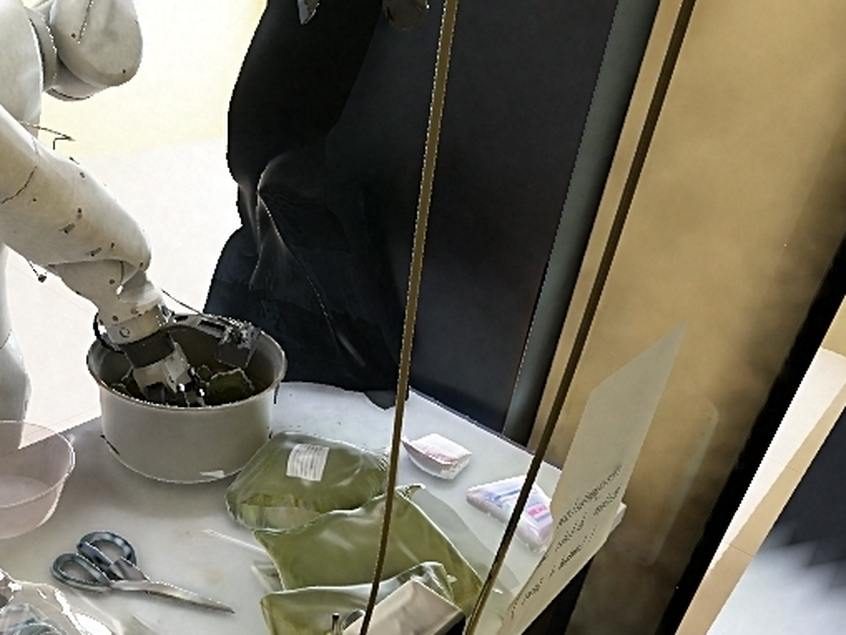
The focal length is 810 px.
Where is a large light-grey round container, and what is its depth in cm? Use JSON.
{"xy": [153, 454], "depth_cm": 95.4}
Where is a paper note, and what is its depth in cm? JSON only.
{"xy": [577, 517], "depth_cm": 75.4}
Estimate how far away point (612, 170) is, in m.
1.043
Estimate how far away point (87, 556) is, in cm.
87.0
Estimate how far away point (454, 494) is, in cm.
105.9
